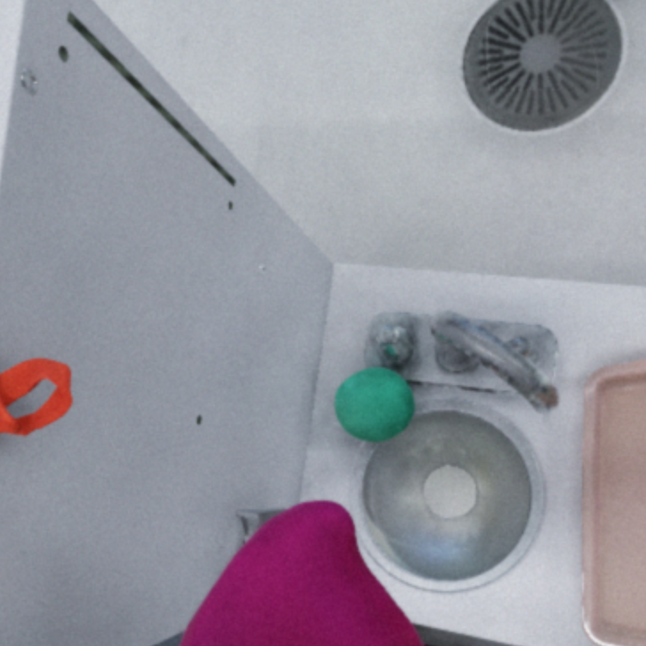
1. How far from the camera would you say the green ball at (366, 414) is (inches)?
Around 20.4 inches.
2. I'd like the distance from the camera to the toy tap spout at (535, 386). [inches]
It's roughly 15.7 inches from the lens.
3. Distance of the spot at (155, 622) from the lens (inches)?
Somewhere near 14.0 inches.
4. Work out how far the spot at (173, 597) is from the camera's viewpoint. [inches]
It's 14.7 inches away.
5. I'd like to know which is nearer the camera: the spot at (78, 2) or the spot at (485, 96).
Going with the spot at (78, 2).
